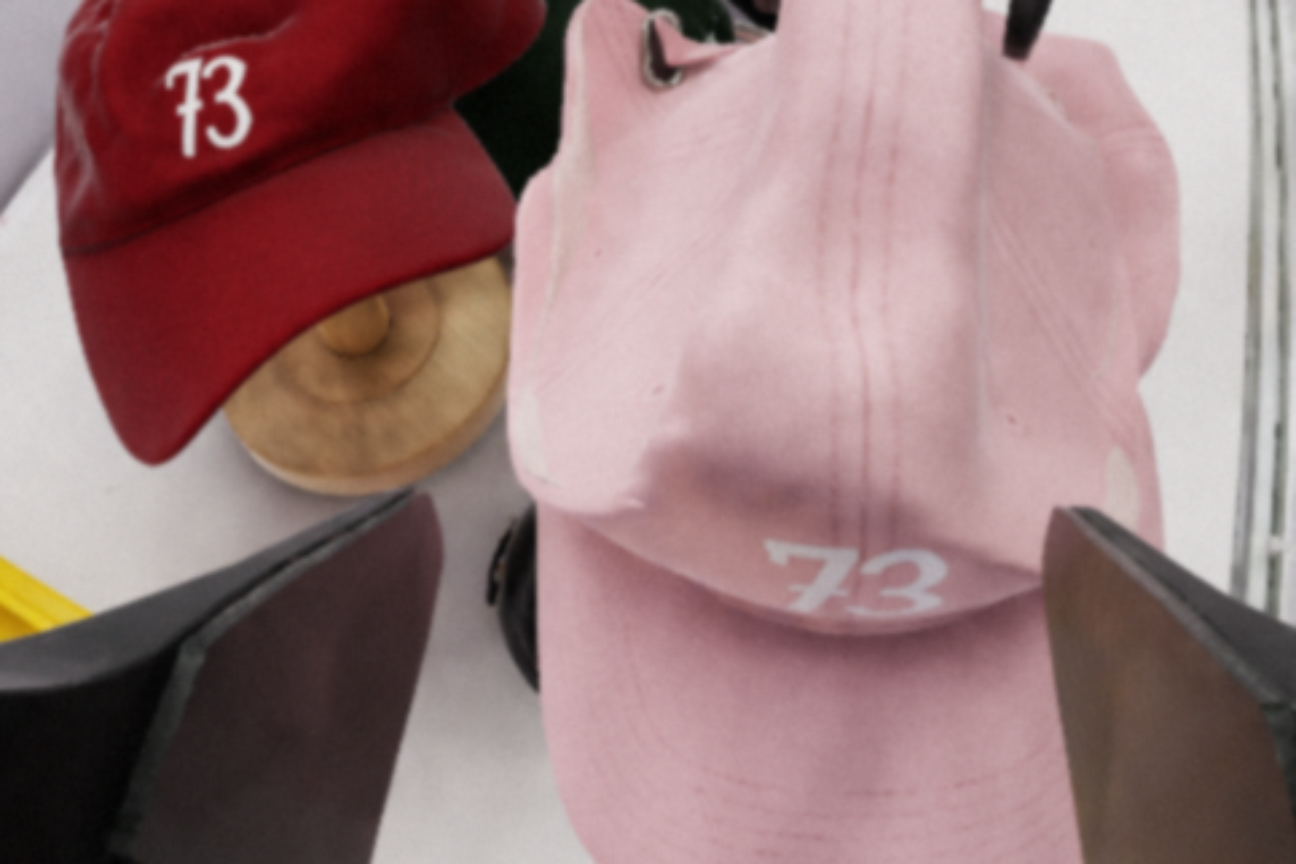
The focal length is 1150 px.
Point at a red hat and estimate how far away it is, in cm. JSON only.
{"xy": [207, 44], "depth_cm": 34.1}
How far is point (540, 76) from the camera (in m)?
0.50
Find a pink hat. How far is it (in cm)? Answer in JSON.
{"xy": [739, 621], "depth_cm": 19.2}
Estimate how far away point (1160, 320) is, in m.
0.24
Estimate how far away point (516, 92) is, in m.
0.51
